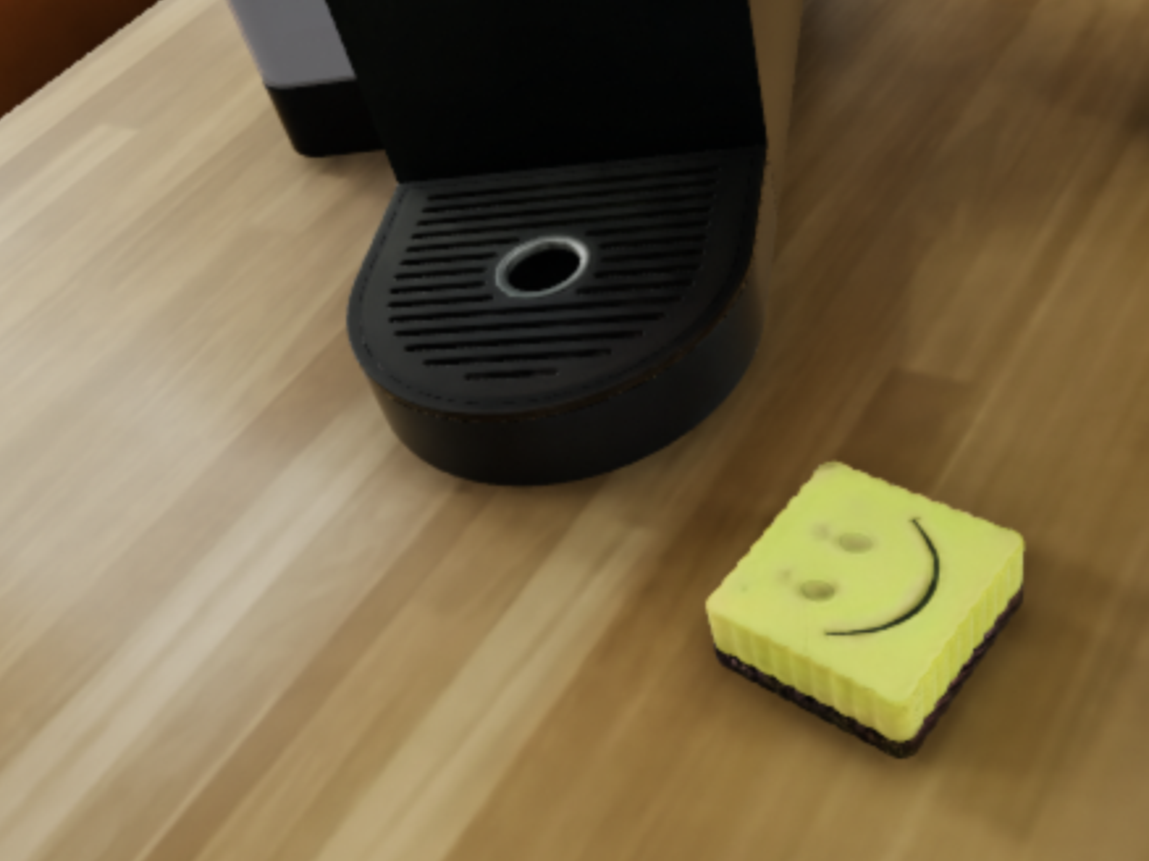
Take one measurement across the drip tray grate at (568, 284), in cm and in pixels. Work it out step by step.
Physical size ≈ 10.8 cm
Edge pixels: (359, 306), (731, 268)
Apparent size = √((731 - 359)² + (306 - 268)²) = 374 px
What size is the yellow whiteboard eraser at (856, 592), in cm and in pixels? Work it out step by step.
Physical size ≈ 5.4 cm
Edge pixels: (761, 540), (980, 659)
Apparent size = √((980 - 761)² + (659 - 540)²) = 249 px
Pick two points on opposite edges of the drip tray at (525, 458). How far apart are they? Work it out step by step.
Physical size ≈ 11.6 cm
Edge pixels: (351, 347), (765, 303)
Apparent size = √((765 - 351)² + (347 - 303)²) = 416 px
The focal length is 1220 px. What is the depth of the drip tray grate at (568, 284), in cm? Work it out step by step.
Depth = focal length · physical size / apparent size = 1220 · 10.8 / 374 = 35.2 cm
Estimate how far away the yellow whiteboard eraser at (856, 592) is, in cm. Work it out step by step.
Depth = focal length · physical size / apparent size = 1220 · 5.4 / 249 = 26.5 cm
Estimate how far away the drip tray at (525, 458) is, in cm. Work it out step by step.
Depth = focal length · physical size / apparent size = 1220 · 11.6 / 416 = 34.0 cm
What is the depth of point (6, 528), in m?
0.374
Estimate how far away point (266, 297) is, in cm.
42.4
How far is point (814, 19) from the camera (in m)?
0.460
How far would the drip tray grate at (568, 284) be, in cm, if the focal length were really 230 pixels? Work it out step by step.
Depth = focal length · physical size / apparent size = 230 · 10.8 / 374 = 6.6 cm
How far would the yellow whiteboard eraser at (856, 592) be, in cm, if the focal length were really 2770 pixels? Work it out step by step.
Depth = focal length · physical size / apparent size = 2770 · 5.4 / 249 = 60.1 cm
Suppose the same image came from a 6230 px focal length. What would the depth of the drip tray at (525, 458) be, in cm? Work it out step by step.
Depth = focal length · physical size / apparent size = 6230 · 11.6 / 416 = 173.7 cm
